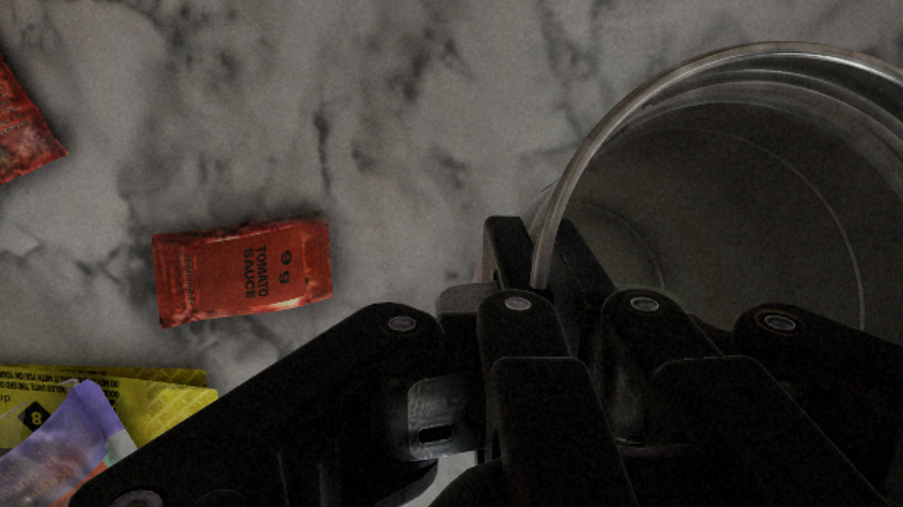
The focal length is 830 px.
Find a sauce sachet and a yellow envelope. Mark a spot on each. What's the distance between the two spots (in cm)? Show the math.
Sauce sachet: pixel (289, 252), depth ≈ 30.3 cm
Yellow envelope: pixel (173, 375), depth ≈ 32.7 cm
Gap in the image plane ≈ 7.0 cm
Depth gap = 32.7 - 30.3 = 2.4 cm
Distance = √(gap in the image plane² + depth gap²) = √(7.0² + 2.4²) = 7.4 cm
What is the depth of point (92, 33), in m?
0.302
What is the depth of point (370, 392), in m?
0.110
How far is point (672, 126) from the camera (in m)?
0.183
